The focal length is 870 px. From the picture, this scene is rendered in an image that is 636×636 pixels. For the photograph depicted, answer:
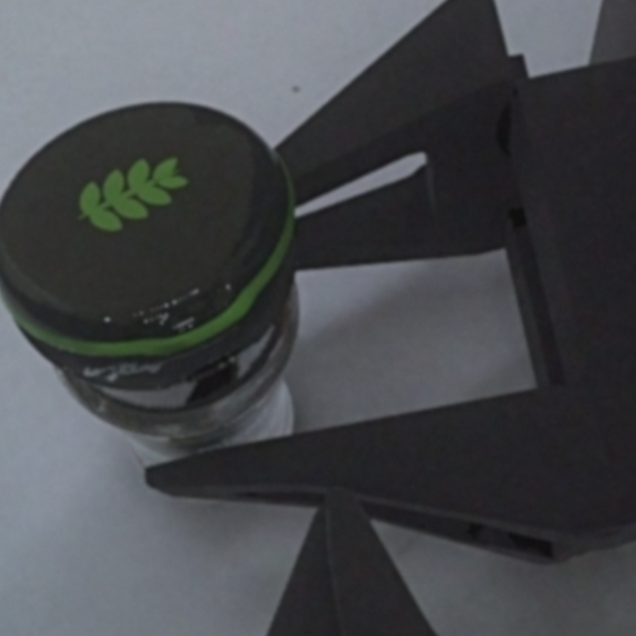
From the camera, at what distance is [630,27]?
14.9 centimetres

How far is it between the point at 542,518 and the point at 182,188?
0.212 ft

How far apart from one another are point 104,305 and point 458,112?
0.230 ft

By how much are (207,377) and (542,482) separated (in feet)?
0.156

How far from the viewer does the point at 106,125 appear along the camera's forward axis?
0.118 metres

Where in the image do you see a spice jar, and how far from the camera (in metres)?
(193, 306), 0.100 metres

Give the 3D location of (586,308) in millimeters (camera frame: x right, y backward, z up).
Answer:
(38, -125, 1)

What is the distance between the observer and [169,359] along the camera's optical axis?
11.2cm

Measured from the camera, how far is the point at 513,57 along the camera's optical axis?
0.161 meters

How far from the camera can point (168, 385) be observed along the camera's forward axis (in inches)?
4.39

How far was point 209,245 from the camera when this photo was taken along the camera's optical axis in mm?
104

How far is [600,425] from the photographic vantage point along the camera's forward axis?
11.9 centimetres

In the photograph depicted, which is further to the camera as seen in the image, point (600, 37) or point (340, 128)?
point (600, 37)

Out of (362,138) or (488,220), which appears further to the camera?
(488,220)

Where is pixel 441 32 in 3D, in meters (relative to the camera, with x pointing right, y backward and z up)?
(0.020, -0.142, 0.046)

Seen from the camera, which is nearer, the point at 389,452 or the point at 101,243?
the point at 101,243

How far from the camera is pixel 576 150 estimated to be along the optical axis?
0.439 ft
